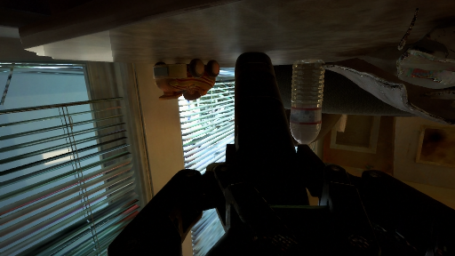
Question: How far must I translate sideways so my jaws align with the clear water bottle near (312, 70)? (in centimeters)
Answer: 13.3 to the right

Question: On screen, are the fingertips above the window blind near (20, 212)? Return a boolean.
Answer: true

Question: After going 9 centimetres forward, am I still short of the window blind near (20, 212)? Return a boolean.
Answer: true

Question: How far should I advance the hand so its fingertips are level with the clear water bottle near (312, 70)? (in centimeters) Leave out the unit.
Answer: 27.4

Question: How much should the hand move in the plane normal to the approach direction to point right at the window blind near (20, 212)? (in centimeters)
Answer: 37.4 to the left / 17.2 down

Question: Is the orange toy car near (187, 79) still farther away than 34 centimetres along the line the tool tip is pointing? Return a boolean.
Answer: false

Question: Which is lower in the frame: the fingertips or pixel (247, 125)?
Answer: the fingertips

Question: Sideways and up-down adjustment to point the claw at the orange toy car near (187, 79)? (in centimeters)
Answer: 9.4 to the left / 3.8 up

